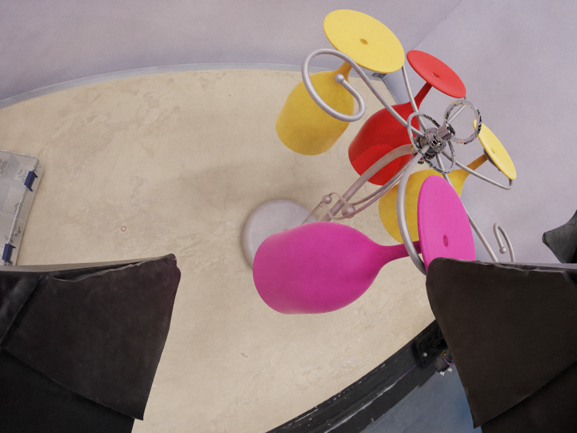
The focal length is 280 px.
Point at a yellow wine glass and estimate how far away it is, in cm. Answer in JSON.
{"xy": [379, 54], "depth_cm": 19.1}
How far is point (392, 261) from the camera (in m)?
0.563
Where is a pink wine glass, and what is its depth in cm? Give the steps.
Location: (286, 262)
Opposite edges: (316, 221), (343, 307)
Apparent size = √((343 − 316)² + (307 − 221)²) = 90 px
Actual size ≈ 7.0 cm
Distance from the camera = focal length × actual size / apparent size = 280 × 7.0 / 90 = 21.8 cm
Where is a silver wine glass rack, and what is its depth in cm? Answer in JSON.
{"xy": [260, 226], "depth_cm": 44.3}
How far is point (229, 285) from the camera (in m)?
0.414
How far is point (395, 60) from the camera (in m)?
0.192
